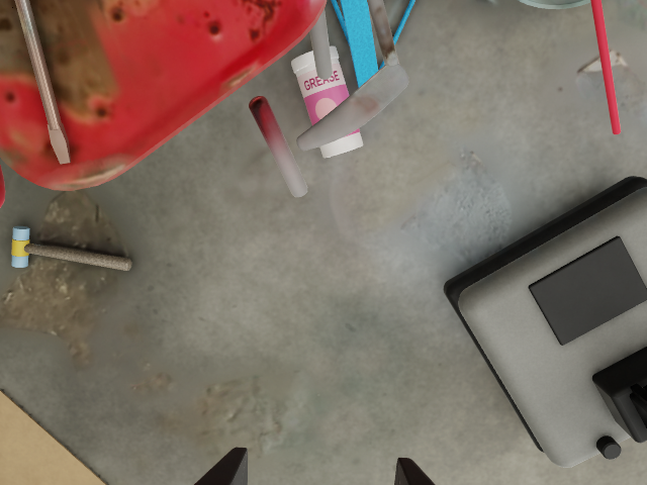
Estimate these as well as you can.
**quick check: the spot at <137, 56> left or right of the tool tip
Use a full sentence.**
The side of the gripper that the spot at <137, 56> is on is the left.

**What lateral and vertical jog brings the TCP onto the line toward the spot at <161, 133>? A rough figure will do. Use a full sentence.**
The horizontal and vertical correction to target the spot at <161, 133> is 0.11 m to the left and 0.05 m up.

**On which side, left or right, of the fingers is the spot at <7, 5>? Use a full sentence.**
For alignment with the spot at <7, 5>, the direction of travel is left.

